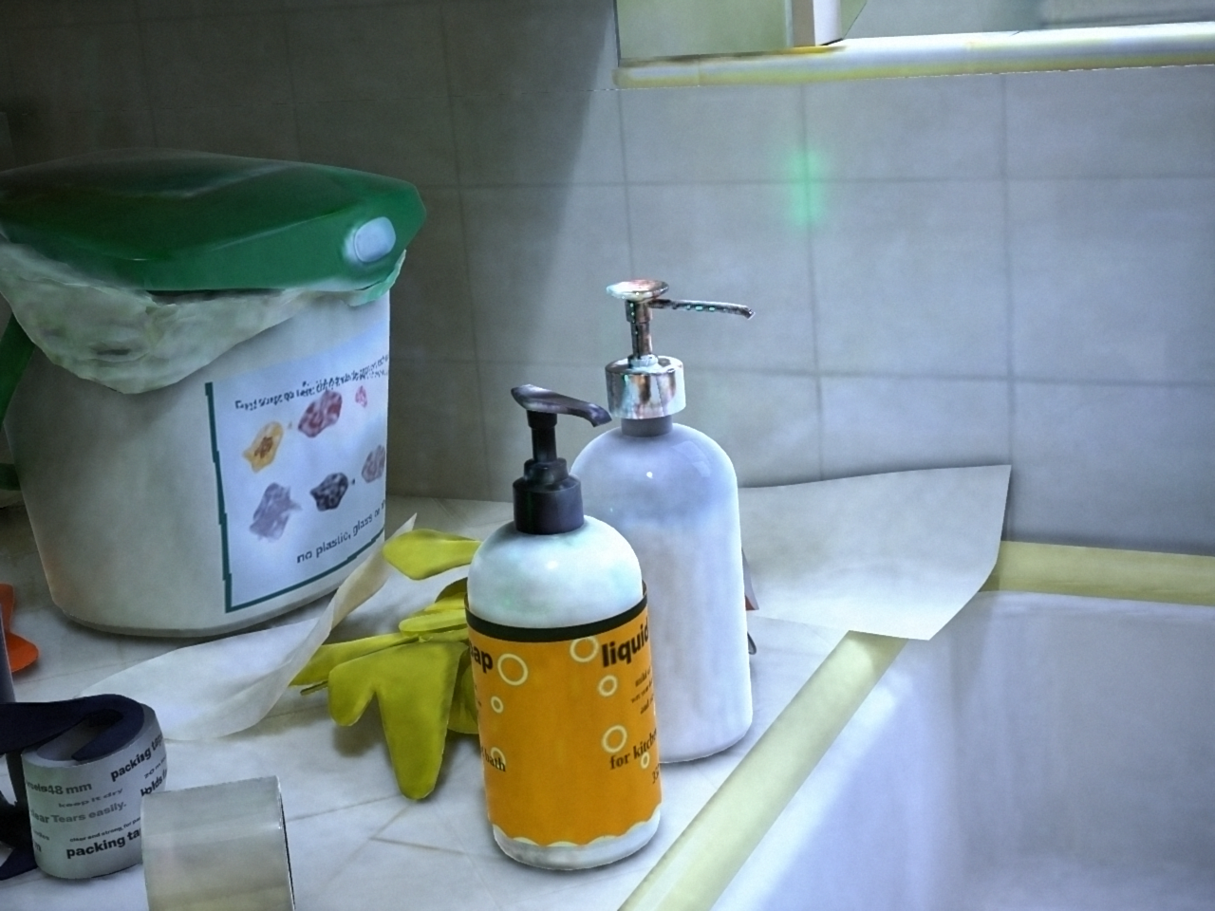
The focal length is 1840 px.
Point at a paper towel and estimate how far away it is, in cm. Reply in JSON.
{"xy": [199, 707], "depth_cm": 88.1}
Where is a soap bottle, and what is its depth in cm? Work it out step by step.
Position in the image: (532, 660)
Edges: (551, 535), (575, 869)
Size in the image = √((575 - 551)² + (869 - 535)²) = 335 px
Actual size ≈ 13.0 cm
Distance = focal length × actual size / size in the image = 1840 × 13.0 / 335 = 71.4 cm
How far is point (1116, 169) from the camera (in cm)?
93.8
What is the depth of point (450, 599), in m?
0.919
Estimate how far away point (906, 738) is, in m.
0.898
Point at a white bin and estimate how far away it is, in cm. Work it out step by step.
Position in the image: (194, 383)
Edges: (213, 153), (213, 634)
Size in the image = 634 - 153 = 481 px
Actual size ≈ 25.2 cm
Distance = focal length × actual size / size in the image = 1840 × 25.2 / 481 = 96.4 cm
